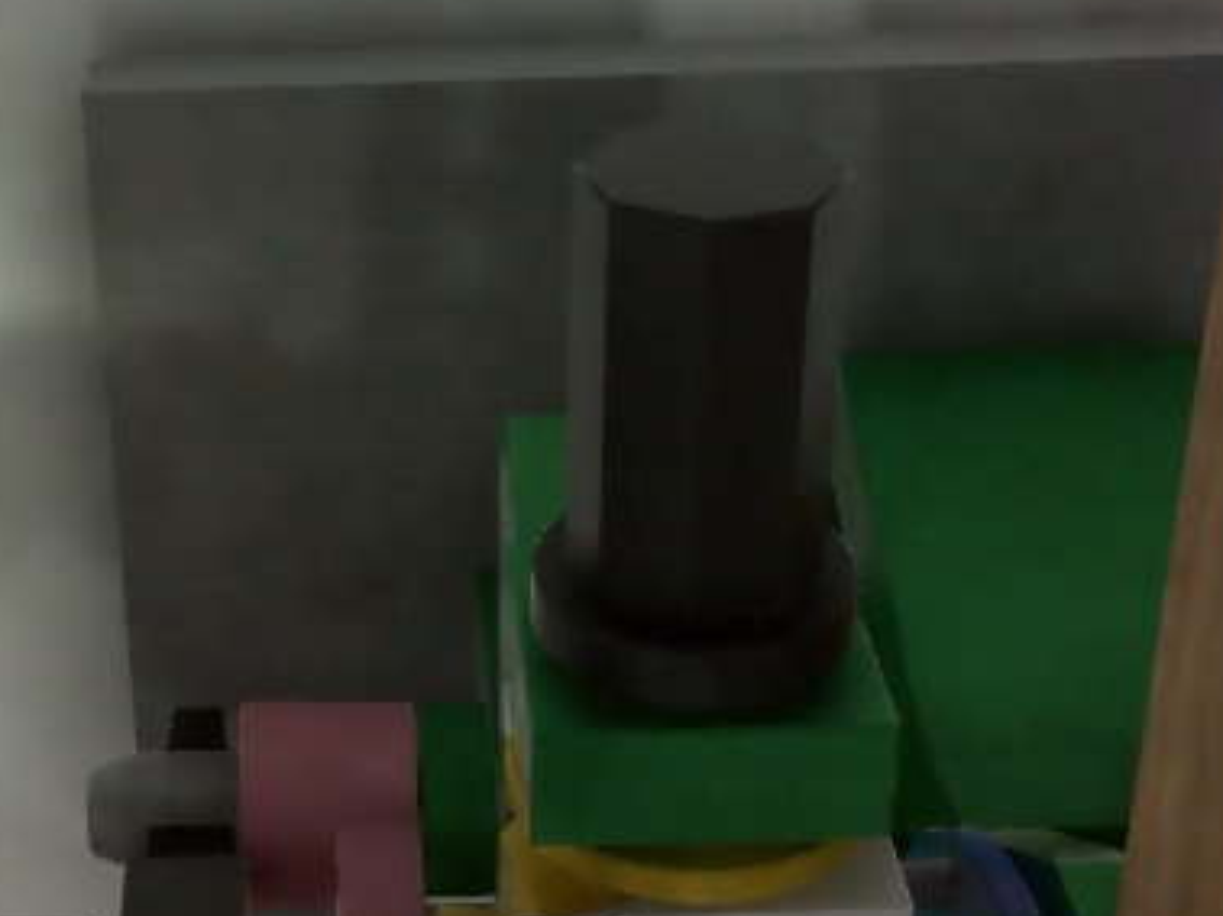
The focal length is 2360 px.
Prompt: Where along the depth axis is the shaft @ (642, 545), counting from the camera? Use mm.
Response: 152 mm

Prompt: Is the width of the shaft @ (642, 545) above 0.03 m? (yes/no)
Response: No

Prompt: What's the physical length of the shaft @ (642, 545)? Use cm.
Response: 3.8 cm

